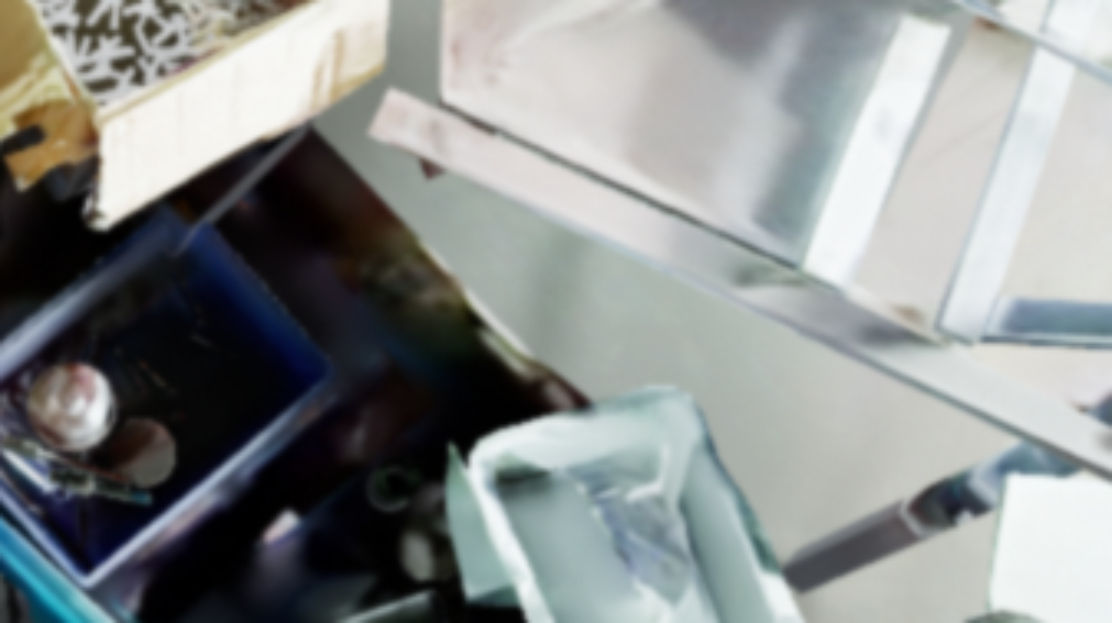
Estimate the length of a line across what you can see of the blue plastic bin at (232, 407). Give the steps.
True span ≈ 28.3 cm
Edge pixels: (3, 503), (260, 283)
Span in the image = √((260 - 3)² + (503 - 283)²) = 338 px
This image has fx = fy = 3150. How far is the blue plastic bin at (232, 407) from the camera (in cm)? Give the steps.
Depth = focal length · true span / span in the image = 3150 · 28.3 / 338 = 263.7 cm
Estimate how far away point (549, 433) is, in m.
2.60
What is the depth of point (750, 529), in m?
2.57
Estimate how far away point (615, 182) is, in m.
2.53
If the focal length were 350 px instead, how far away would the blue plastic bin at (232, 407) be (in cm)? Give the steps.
Depth = focal length · true span / span in the image = 350 · 28.3 / 338 = 29.3 cm
